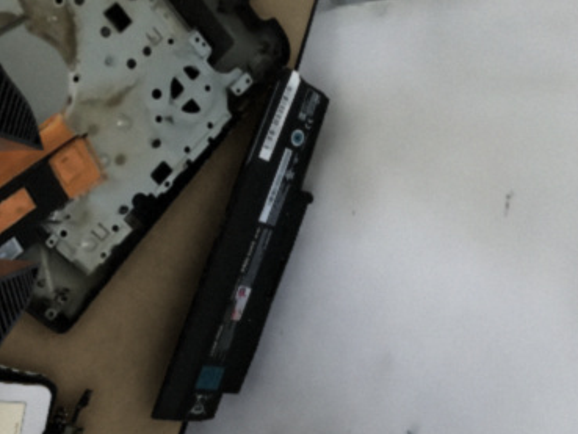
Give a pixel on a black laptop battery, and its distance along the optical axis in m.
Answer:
(249, 279), 0.288 m

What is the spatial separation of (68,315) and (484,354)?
0.651 ft

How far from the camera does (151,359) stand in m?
0.274

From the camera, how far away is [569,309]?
0.201m

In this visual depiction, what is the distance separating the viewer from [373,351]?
0.857 ft

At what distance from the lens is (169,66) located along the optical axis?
9.63 inches

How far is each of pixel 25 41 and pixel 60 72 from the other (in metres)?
0.022

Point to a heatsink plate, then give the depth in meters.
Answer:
(25, 187), 0.204 meters

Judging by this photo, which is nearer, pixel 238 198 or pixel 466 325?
pixel 466 325

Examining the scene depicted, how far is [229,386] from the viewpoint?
29.5 centimetres

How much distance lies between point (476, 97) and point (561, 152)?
59 millimetres

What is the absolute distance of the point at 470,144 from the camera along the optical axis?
257 millimetres

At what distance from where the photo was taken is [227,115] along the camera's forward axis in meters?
0.271

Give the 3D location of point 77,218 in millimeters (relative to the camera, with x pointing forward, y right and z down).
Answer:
(227, -98, 1)

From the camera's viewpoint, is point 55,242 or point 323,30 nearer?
point 55,242

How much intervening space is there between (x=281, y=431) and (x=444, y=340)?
0.111 metres

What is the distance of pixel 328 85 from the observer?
13.44 inches

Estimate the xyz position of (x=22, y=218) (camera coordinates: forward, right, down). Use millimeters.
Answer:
(205, -116, 1)

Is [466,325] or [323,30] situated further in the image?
[323,30]
